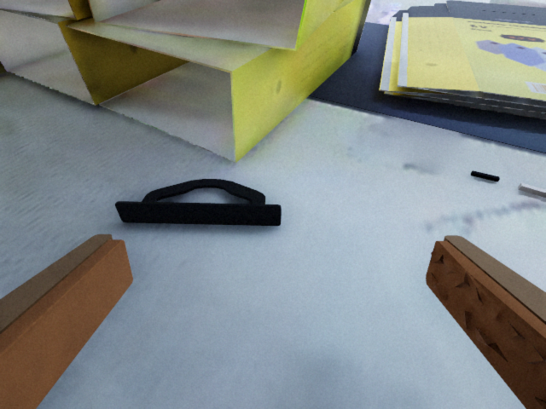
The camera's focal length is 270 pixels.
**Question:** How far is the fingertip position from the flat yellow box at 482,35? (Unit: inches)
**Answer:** 11.1 inches

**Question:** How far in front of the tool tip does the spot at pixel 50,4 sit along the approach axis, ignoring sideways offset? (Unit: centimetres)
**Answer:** 13.2 centimetres

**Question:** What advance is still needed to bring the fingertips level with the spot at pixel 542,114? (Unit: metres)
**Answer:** 0.118 metres

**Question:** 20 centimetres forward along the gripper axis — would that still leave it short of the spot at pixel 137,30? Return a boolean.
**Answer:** false

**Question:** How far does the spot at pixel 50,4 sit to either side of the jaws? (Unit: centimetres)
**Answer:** left 13.0 centimetres

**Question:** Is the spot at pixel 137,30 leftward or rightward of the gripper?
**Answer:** left

